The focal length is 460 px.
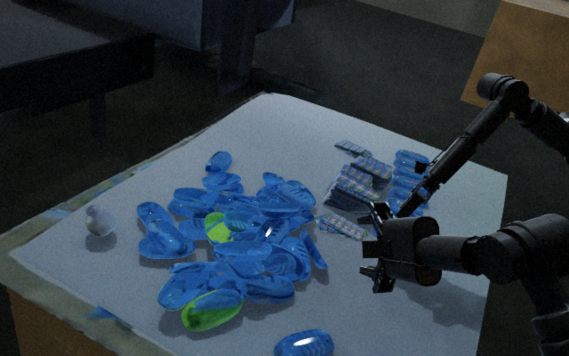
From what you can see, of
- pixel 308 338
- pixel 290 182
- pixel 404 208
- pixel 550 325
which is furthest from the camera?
pixel 290 182

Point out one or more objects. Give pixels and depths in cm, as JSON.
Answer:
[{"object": "blue soap dish", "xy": [318, 257], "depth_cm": 95.5}]

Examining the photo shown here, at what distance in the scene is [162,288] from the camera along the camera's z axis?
0.816 m

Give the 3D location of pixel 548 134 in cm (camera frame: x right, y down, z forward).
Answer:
(58.0, -9.5, 100.5)

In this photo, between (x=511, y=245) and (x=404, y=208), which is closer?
(x=511, y=245)

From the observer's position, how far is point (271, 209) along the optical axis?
1.037 metres

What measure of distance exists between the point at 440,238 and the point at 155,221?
59.9 centimetres

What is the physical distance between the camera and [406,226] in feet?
2.173

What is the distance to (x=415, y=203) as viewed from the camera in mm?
956

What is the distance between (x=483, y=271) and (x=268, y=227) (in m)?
0.531

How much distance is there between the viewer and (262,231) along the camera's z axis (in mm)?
984

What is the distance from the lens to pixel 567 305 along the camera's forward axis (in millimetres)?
482

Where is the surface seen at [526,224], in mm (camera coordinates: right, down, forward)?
(273, 53, 515)

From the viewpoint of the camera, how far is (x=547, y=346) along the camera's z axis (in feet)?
1.586

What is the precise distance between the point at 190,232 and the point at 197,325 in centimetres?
26.4

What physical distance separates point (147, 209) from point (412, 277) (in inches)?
25.03

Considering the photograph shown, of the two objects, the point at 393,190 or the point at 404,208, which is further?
the point at 393,190

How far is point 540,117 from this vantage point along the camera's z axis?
0.992 metres
